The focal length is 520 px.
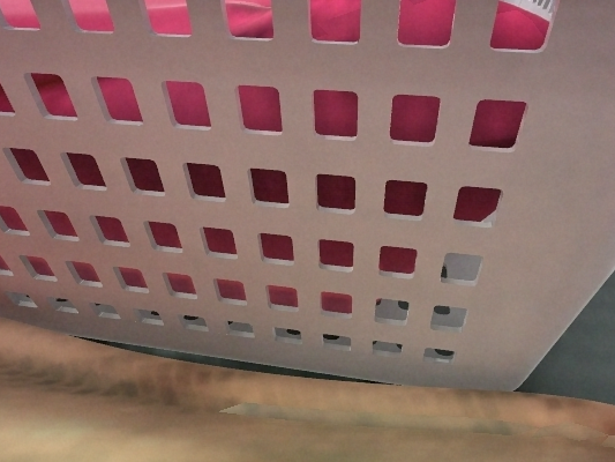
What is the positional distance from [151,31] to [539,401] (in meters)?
0.093

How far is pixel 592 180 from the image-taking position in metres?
0.070

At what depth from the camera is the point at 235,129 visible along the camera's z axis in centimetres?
7.4

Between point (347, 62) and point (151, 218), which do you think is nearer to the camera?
point (347, 62)

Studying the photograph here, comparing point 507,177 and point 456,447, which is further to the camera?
point 456,447

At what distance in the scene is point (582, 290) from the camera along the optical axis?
0.289ft

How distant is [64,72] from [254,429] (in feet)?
0.216

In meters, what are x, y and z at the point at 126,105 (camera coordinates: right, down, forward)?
(-0.033, -0.023, 0.096)

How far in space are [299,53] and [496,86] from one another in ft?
0.080

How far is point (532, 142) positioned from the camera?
6.7 centimetres

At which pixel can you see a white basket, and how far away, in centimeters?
[505,296], 8.9 centimeters

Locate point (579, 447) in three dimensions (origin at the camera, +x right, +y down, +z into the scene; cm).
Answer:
(5.0, 3.9, 9.4)

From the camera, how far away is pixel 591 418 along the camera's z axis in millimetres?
97

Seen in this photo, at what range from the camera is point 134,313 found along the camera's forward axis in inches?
4.52

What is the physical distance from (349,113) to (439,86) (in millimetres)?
21

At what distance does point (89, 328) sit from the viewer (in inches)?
4.93

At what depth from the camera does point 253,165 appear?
0.257 ft
